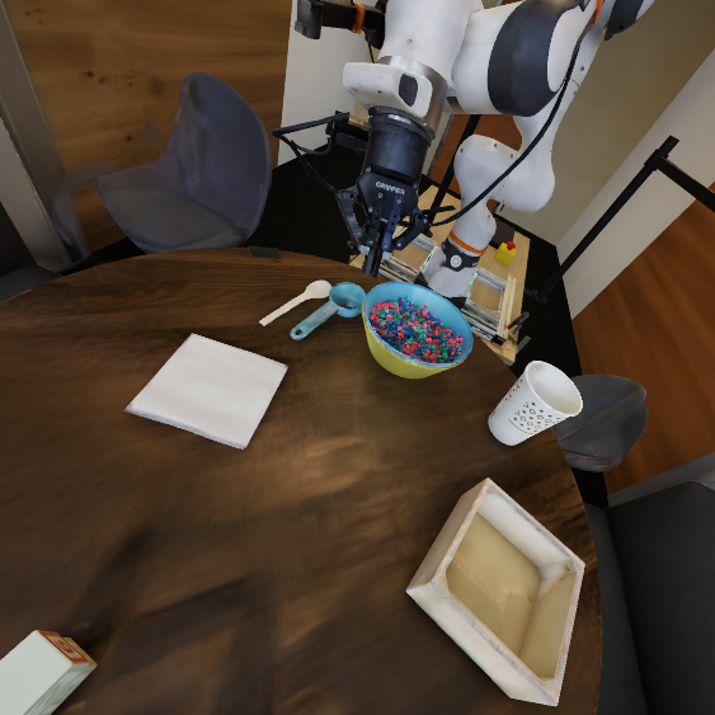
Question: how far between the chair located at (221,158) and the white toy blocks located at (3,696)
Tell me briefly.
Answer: Estimated: 81.5 in.

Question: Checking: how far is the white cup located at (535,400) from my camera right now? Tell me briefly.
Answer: About 15.0 in.

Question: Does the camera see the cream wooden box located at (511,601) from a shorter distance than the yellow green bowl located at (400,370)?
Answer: Yep

